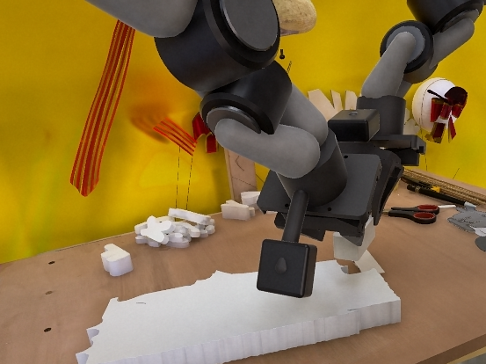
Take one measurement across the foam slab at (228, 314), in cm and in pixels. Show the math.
Actual span: about 30.9 cm
Endpoints: (90, 345), (384, 280)
Span in the image = sqrt((384 - 90)^2 + (345 - 280)^2) = 301 px
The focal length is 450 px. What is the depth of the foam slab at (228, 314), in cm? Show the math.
Distance = focal length * actual span / span in the image = 450 * 30.9 / 301 = 46.2 cm
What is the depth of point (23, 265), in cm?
68.5
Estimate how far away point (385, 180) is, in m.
0.494
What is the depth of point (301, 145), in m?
0.334
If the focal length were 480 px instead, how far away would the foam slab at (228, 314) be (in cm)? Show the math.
Distance = focal length * actual span / span in the image = 480 * 30.9 / 301 = 49.3 cm
